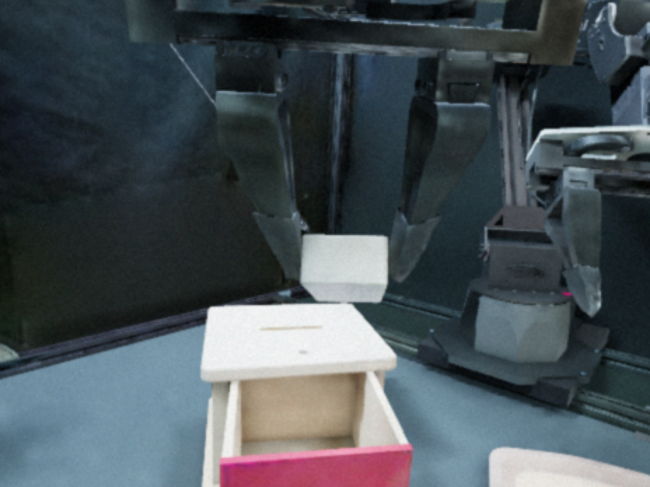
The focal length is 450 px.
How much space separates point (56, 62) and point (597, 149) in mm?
569

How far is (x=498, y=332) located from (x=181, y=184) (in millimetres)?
489

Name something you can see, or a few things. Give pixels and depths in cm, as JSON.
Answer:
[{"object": "wooden drawer cabinet", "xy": [303, 444], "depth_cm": 38.3}, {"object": "white block", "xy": [360, 281], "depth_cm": 18.5}]

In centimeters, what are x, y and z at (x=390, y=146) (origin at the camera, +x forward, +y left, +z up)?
(83.8, -12.3, 18.0)

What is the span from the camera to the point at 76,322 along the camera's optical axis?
0.599 metres

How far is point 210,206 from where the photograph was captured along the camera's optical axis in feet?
2.386

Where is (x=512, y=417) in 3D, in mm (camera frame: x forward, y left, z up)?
(465, -202, -189)

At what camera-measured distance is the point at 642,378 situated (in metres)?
0.572

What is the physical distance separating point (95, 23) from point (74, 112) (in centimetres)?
11.1

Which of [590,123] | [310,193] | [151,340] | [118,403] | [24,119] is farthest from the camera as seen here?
[310,193]

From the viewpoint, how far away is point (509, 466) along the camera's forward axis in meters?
0.371

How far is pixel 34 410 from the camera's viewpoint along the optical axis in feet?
1.505

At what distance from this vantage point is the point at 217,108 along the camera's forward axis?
0.500 feet

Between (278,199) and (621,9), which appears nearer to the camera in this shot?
(278,199)

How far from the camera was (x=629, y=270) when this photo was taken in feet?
2.094

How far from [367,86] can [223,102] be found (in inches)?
30.16

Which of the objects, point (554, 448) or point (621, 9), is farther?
point (554, 448)

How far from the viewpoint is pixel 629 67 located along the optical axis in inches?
12.00
